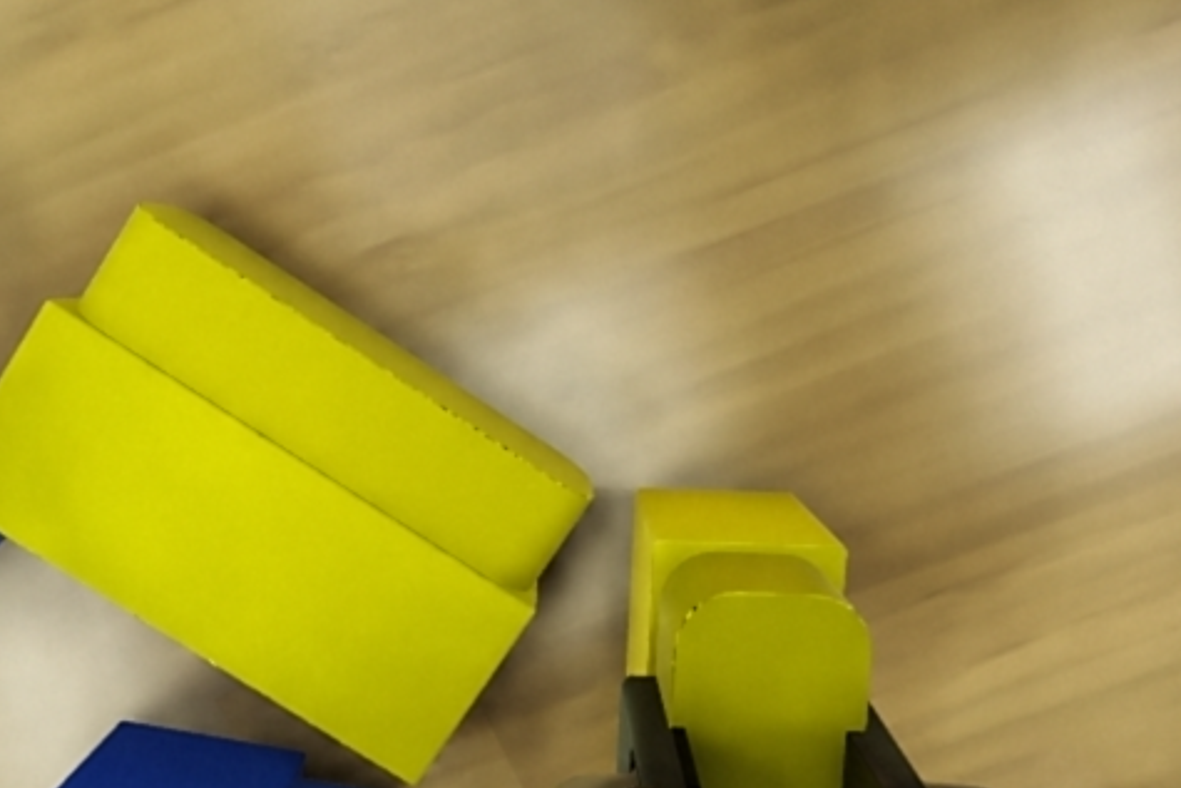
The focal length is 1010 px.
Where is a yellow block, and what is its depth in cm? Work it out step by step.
Position in the image: (396, 525)
Opposite edges: (28, 330), (519, 632)
Size in pixels = sqrt((519 - 28)**2 + (632 - 330)**2) = 576 px
True size ~ 9.4 cm
Distance = focal length * true size / size in pixels = 1010 * 9.4 / 576 = 16.5 cm
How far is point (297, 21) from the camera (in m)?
0.187
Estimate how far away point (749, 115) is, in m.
0.190
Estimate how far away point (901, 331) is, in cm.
19.5
